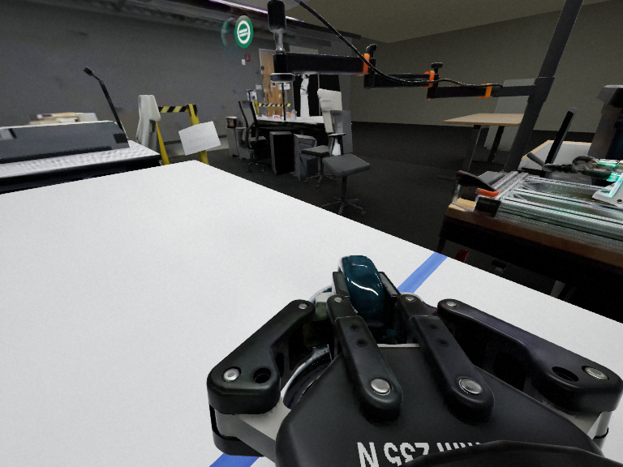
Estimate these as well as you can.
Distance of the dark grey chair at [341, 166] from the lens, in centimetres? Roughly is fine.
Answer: 203 centimetres
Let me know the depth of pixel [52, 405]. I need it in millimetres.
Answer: 243 millimetres
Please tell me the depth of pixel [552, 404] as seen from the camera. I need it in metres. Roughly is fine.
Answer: 0.08 metres
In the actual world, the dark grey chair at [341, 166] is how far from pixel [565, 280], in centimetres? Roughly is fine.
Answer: 172 centimetres
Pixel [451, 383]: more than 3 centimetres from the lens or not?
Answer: yes
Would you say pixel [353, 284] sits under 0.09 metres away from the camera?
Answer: no
